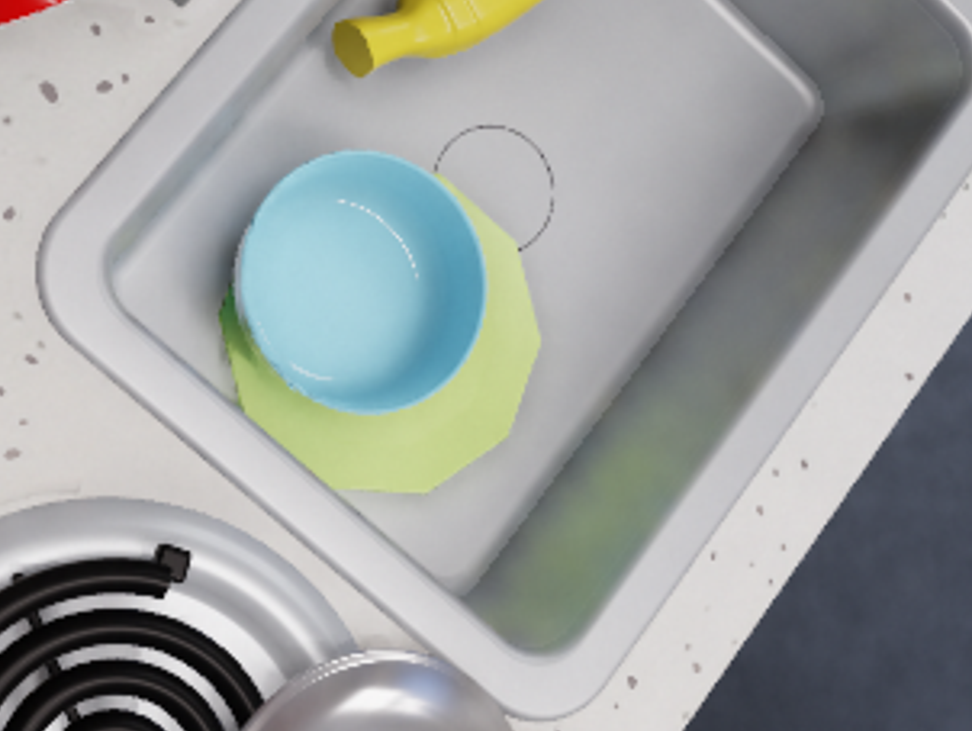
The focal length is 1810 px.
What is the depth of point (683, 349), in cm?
55.5
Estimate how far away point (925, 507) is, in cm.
111.0
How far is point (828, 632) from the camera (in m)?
1.085
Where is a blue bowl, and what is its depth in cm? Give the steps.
Pixel: (349, 230)
Endpoints: (306, 395), (419, 167)
Size in pixels = √((419 − 306)² + (395 − 167)²) = 254 px
Real size ≈ 7.4 cm
Depth = focal length × real size / size in pixels = 1810 × 7.4 / 254 = 52.7 cm
